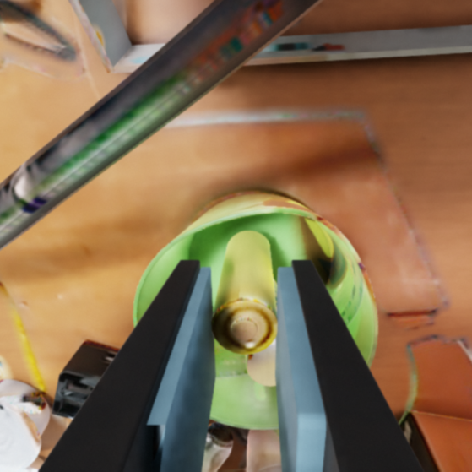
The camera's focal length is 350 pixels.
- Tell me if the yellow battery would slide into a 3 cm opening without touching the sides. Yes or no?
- yes
